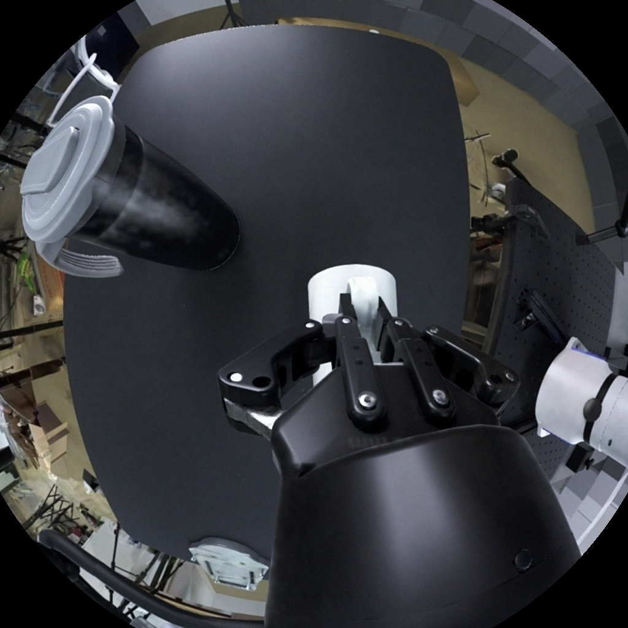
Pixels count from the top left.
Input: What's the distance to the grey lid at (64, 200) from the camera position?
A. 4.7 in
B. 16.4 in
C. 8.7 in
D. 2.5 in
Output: D
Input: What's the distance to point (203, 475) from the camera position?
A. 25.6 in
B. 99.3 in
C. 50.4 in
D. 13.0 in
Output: D
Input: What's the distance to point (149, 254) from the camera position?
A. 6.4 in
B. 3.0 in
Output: A
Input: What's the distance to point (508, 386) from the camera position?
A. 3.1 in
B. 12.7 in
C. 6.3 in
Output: A
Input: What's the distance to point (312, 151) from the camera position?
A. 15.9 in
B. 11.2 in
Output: B
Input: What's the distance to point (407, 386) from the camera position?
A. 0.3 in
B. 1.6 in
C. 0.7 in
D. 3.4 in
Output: D
